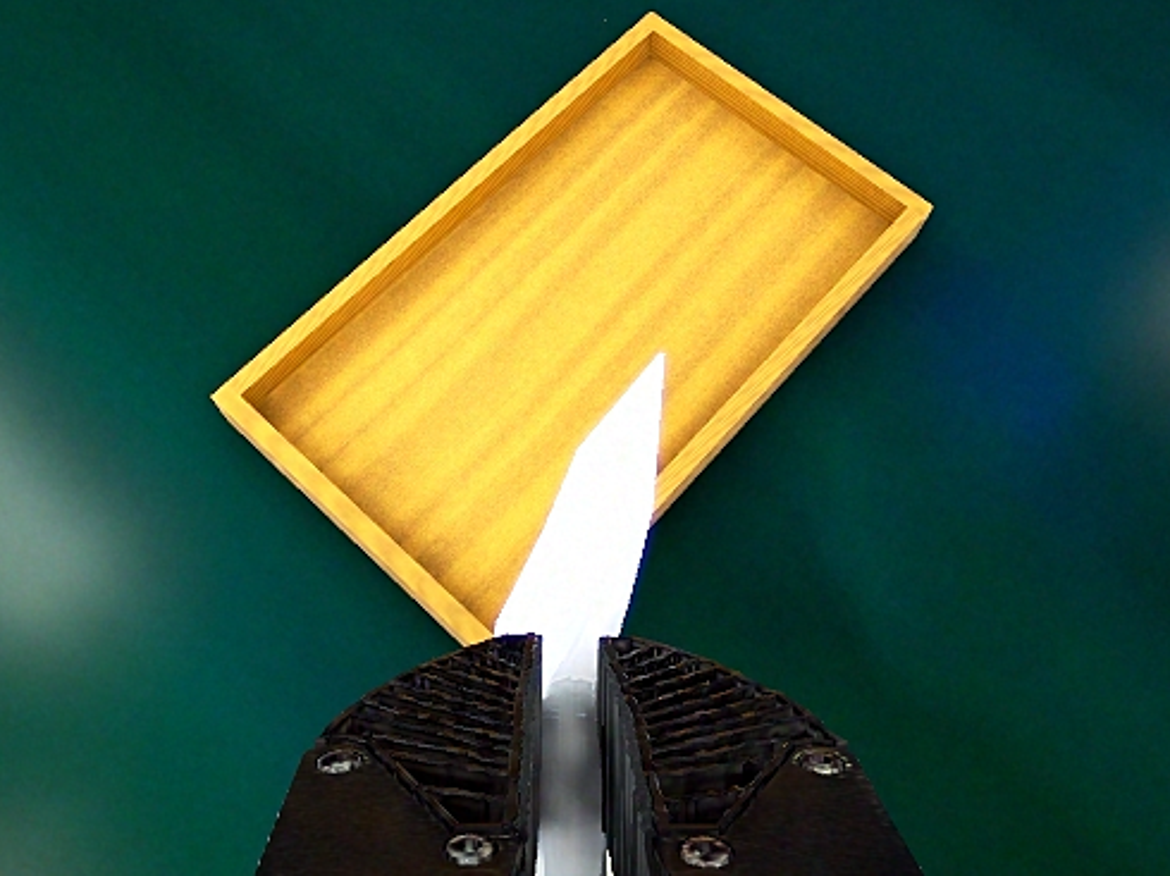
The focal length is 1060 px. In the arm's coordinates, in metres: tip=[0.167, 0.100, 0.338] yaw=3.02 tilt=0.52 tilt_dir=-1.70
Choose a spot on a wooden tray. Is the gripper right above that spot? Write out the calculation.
Wooden tray: at (325, 497)
Spot straight below the gripper: (550, 794)
Error right in the picture ≈ -0.085 m
Error up in the picture ≈ 0.104 m
Picture right, in the arm's axes = (cos(yaw), sin(yaw)) = (cos(3.02), sin(3.02)) = (-0.993, 0.121)
Picture up, in the arm's axes = (-sin(yaw), cos(yaw)) = (-0.121, -0.993)
Move = error right × picture right + error up × picture up = -0.085 × (-0.993, 0.121) + 0.104 × (-0.121, -0.993) = (0.072, -0.114) m
New position = tip + move = (0.167, 0.100) + (0.072, -0.114) = (0.239, -0.014) m
Distance to move = √(0.072² + (-0.114)²) = 0.135 m
Lined up (within 0.02 m)? 0.135 ≥ 0.02, so no
